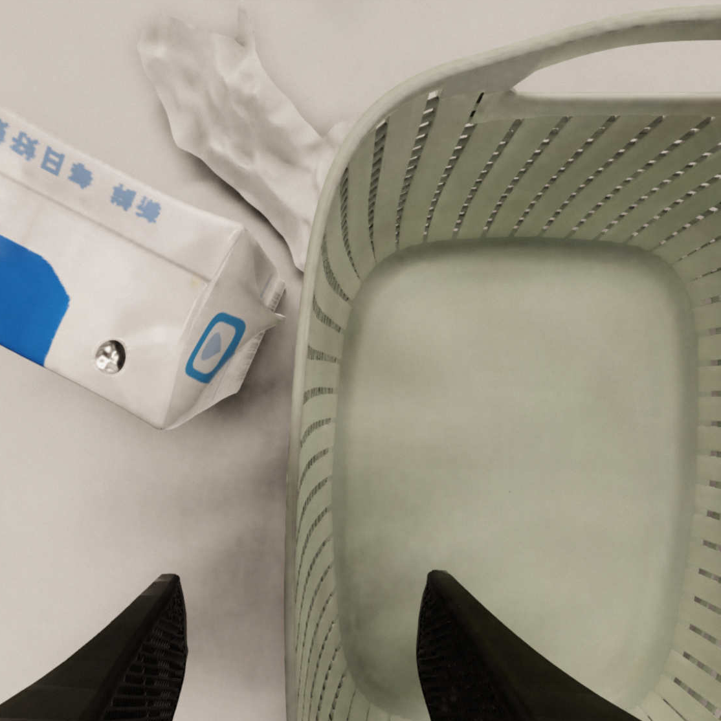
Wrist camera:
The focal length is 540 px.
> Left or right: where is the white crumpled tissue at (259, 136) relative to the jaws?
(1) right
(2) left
(2) left
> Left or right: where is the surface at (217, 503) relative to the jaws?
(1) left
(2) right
(1) left
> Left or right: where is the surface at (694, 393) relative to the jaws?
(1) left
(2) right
(2) right
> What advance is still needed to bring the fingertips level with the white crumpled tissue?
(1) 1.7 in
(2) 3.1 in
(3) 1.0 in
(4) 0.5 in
(2) 3.1 in
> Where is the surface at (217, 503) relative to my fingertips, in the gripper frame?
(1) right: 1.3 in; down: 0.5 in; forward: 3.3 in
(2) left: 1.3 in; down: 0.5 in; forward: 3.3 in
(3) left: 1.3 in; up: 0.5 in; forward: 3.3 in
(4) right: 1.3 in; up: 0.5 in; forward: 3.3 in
(2) left: 1.3 in; down: 0.5 in; forward: 3.3 in
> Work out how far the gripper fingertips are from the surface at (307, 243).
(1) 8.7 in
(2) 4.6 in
(2) 4.6 in
